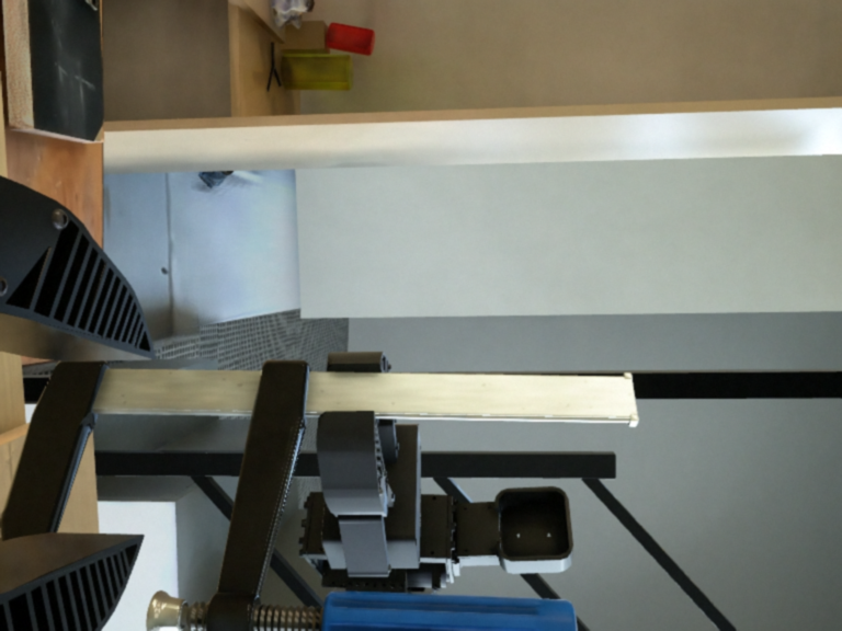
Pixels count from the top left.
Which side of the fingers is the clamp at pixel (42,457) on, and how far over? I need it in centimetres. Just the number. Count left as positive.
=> +11.4
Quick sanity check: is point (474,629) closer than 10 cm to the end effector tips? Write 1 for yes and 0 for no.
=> 0
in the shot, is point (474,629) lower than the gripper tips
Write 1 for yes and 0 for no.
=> 1
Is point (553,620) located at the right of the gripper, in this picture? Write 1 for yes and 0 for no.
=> 1
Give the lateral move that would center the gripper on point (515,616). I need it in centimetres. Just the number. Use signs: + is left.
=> -9.6
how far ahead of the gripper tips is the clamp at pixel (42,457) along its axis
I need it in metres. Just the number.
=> 0.151
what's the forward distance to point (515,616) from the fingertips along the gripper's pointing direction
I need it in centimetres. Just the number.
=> 13.9
